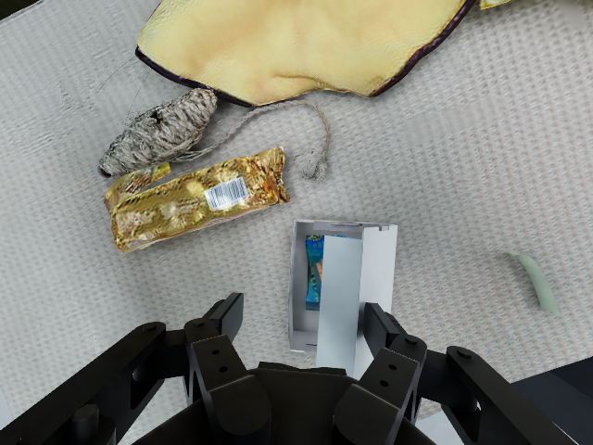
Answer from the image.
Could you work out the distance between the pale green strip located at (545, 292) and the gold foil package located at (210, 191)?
About 0.344 m.

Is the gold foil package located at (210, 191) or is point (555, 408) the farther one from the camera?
Point (555, 408).

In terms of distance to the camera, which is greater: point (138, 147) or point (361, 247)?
Point (138, 147).

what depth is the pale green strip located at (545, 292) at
About 0.226 m.

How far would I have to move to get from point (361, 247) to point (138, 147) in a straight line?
About 0.230 m.

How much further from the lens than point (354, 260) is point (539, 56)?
About 0.095 m.

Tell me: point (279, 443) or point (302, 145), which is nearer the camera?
Point (279, 443).

